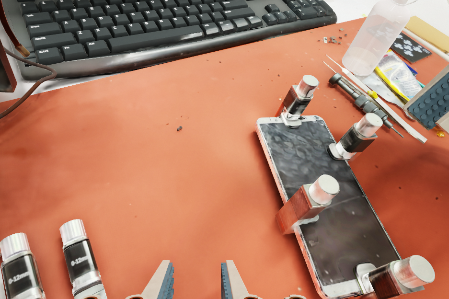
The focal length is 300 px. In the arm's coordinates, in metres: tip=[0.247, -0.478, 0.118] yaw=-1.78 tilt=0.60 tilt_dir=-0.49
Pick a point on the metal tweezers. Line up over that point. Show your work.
Metal tweezers: at (374, 95)
Where the gripper would land: (189, 291)
Offset right in the picture ≈ 0.211 m
Offset up in the picture ≈ 0.208 m
Picture right, in the arm's axes = (cos(yaw), sin(yaw)) = (cos(-1.78), sin(-1.78)) = (-0.208, -0.978)
Picture up, in the arm's axes = (-sin(yaw), cos(yaw)) = (0.978, -0.208)
Move = offset right · picture right + offset up · picture up = 0.211 · (-0.208, -0.978) + 0.208 · (0.978, -0.208) = (0.160, -0.250) m
New position = tip + move = (0.247, -0.478) + (0.160, -0.250) = (0.407, -0.728) m
Length of the move = √(0.160² + (-0.250)²) = 0.297 m
Lined up before moving (within 0.02 m)? 0.297 ≥ 0.02, so no
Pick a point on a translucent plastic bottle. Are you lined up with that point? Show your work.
Translucent plastic bottle: at (364, 63)
Where the gripper would land: (189, 291)
Offset right in the picture ≈ 0.215 m
Offset up in the picture ≈ 0.259 m
Picture right, in the arm's axes = (cos(yaw), sin(yaw)) = (cos(-1.78), sin(-1.78)) = (-0.208, -0.978)
Picture up, in the arm's axes = (-sin(yaw), cos(yaw)) = (0.978, -0.208)
Move = offset right · picture right + offset up · picture up = 0.215 · (-0.208, -0.978) + 0.259 · (0.978, -0.208) = (0.209, -0.264) m
New position = tip + move = (0.247, -0.478) + (0.209, -0.264) = (0.456, -0.742) m
Length of the move = √(0.209² + (-0.264)²) = 0.337 m
Lined up (within 0.02 m)? 0.337 ≥ 0.02, so no
